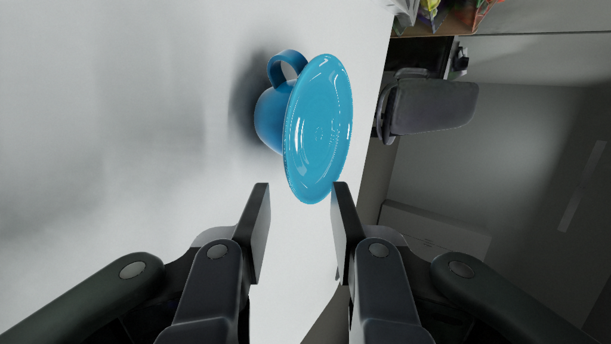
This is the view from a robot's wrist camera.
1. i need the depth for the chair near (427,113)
145.0cm
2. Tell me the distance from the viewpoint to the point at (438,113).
142.2cm
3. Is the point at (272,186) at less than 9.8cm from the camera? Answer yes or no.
No
